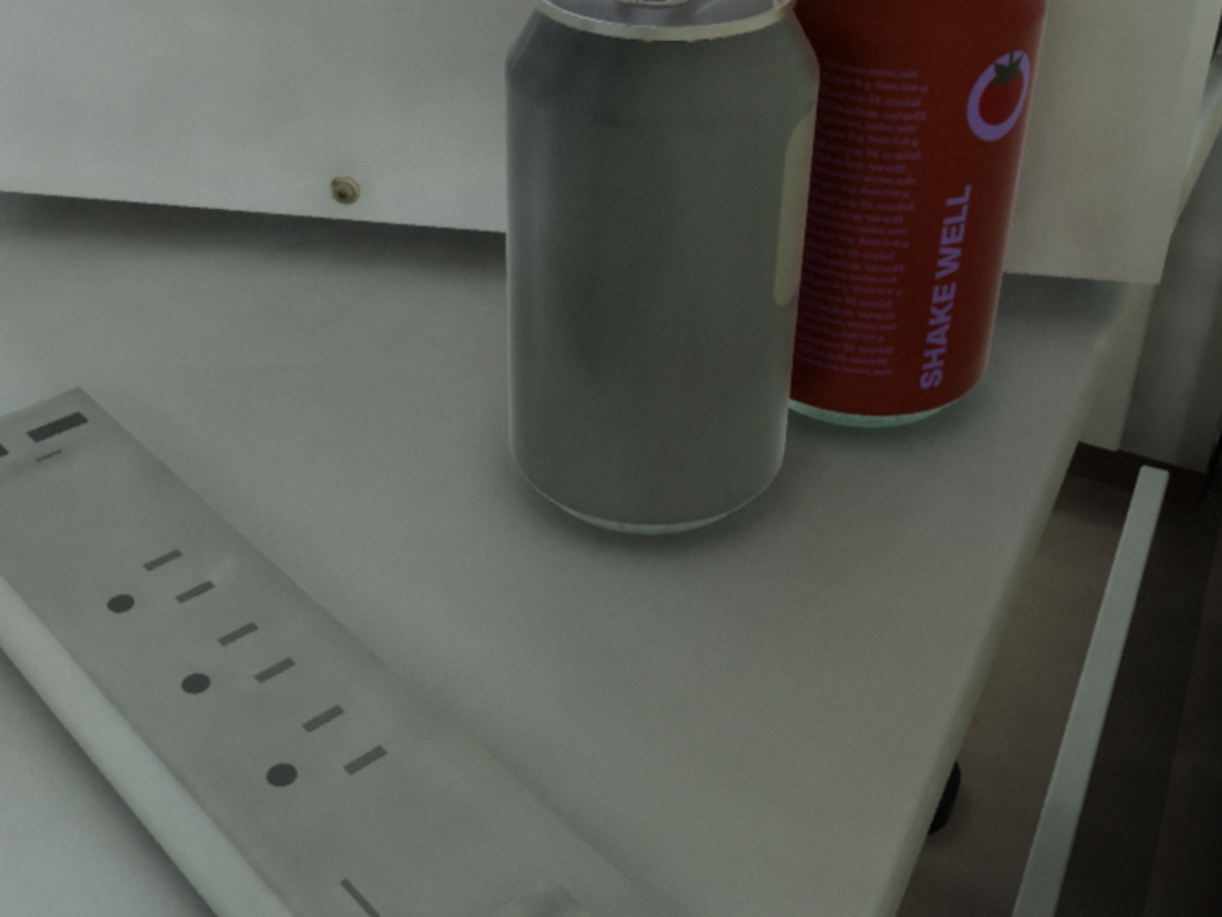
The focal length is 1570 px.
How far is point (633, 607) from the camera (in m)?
0.340
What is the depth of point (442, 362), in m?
0.427
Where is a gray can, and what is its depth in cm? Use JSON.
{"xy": [698, 272], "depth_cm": 31.8}
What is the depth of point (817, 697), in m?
0.316
